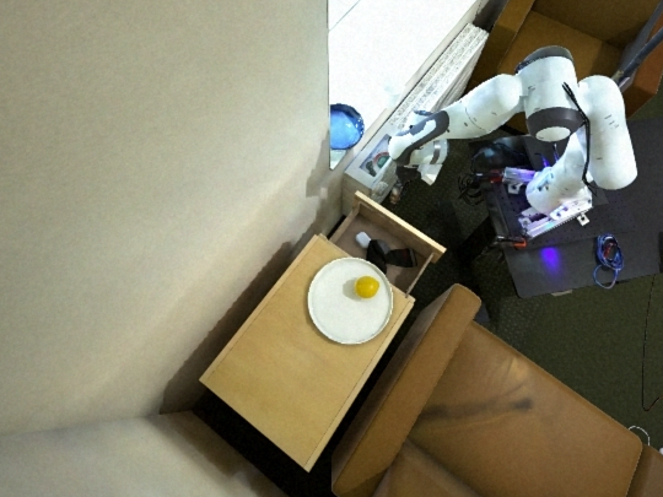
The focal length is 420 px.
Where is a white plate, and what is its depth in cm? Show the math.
Pixel: (352, 323)
Edge pixels: (350, 258), (350, 343)
Size in the image = 343 − 258 = 85 px
Actual size ≈ 26.2 cm
Distance from the camera = focal length × actual size / size in the image = 420 × 26.2 / 85 = 129.5 cm
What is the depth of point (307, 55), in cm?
89.8
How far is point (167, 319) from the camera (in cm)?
103.5
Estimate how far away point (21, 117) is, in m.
0.447
